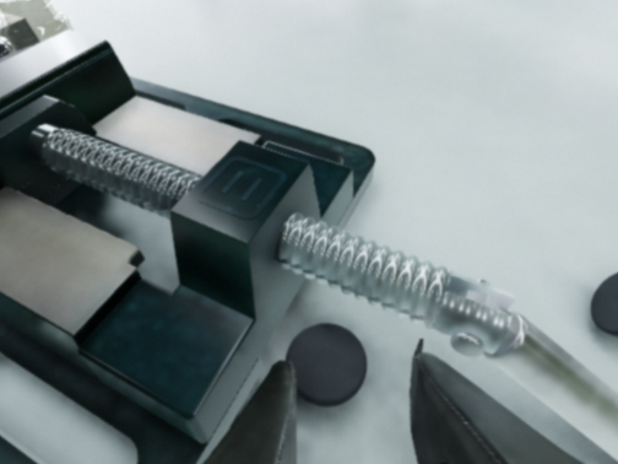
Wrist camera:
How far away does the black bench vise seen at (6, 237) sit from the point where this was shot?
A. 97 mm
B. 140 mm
A
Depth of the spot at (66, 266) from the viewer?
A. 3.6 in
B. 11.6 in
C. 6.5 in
A
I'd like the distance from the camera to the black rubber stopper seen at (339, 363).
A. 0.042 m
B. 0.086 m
B
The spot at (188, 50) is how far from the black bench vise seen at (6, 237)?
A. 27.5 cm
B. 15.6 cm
B
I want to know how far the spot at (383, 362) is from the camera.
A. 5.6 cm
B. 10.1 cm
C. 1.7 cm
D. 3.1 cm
B
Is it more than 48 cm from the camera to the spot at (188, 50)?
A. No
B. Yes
A
